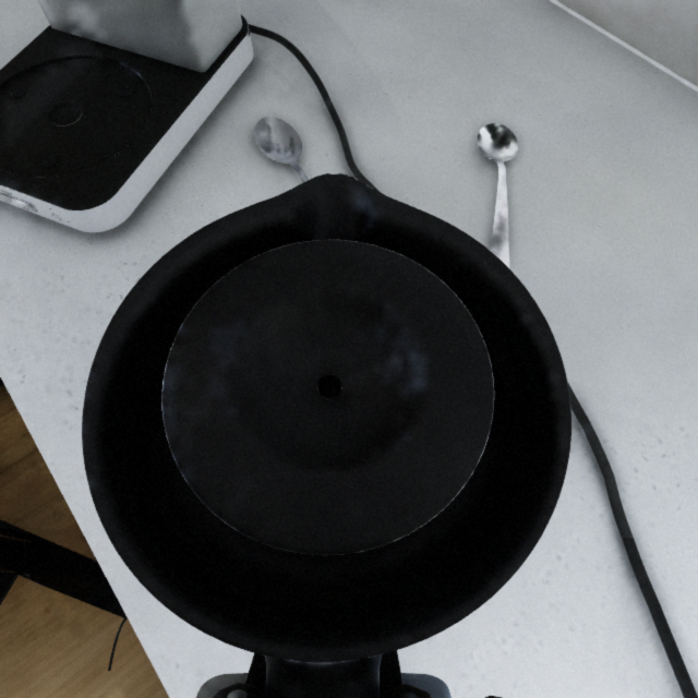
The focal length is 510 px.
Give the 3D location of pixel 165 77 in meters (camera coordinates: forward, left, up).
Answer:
(0.438, 0.158, 0.233)

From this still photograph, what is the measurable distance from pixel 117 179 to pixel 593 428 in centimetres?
38.8

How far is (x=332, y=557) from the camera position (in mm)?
145

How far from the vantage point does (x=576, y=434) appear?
1.110ft

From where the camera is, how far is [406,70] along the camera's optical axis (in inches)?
19.70

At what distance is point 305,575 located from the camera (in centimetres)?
14.3

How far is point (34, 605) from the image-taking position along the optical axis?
1.12 meters

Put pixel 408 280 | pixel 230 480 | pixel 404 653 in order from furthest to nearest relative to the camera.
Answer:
pixel 404 653, pixel 408 280, pixel 230 480

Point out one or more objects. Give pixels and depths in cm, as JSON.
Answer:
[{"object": "metal spoon", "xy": [497, 139], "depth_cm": 45.4}]

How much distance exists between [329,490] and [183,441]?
0.127 ft

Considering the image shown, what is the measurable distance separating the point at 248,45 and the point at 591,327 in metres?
0.40

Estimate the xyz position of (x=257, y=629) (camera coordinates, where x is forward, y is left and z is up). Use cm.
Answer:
(12.0, 2.1, -6.6)

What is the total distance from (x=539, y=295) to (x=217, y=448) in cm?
32.1

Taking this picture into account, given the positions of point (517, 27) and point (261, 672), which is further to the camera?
point (517, 27)

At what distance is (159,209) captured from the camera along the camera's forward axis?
0.42 metres

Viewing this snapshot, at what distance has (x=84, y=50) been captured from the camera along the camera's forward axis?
1.492 feet

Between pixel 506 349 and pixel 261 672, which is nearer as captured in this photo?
pixel 261 672

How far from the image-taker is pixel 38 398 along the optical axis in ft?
1.16
